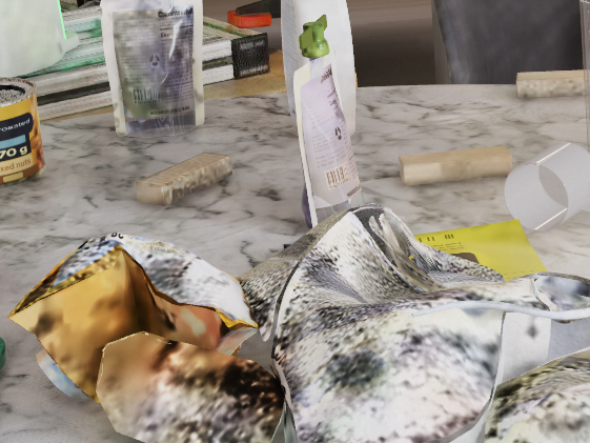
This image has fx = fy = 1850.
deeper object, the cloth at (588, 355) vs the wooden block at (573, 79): the wooden block
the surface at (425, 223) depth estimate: 120.1 cm
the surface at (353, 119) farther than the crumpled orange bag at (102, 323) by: 45.1 cm
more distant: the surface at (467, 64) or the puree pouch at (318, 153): the surface at (467, 64)
